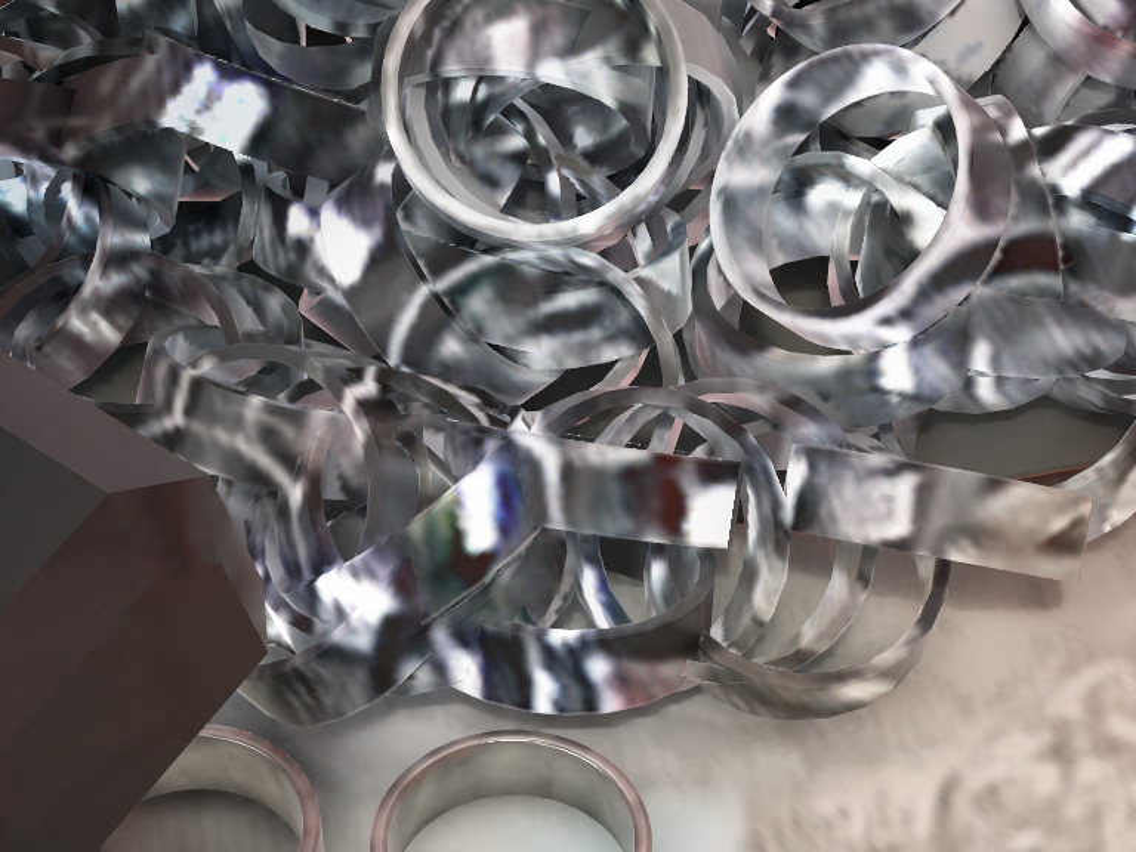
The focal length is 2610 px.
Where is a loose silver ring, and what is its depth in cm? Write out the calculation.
Location: (521, 774)
Edge pixels: (387, 790), (637, 790)
Span in the image = 637 - 387 = 250 px
Actual span ≈ 3.4 cm
Distance from the camera = focal length * actual span / span in the image = 2610 * 3.4 / 250 = 35.5 cm
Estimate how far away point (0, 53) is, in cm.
42.4
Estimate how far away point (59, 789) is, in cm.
22.3
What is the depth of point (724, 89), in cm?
40.1
